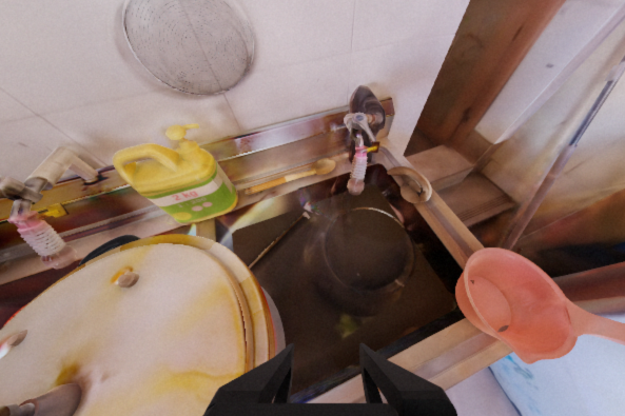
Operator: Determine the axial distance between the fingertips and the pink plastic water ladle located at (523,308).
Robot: 228 mm
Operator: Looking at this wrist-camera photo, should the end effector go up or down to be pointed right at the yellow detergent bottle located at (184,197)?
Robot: up
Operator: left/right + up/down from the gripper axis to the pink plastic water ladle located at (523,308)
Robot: 363 mm right, then 81 mm down
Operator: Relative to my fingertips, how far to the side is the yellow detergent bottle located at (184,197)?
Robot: 298 mm left
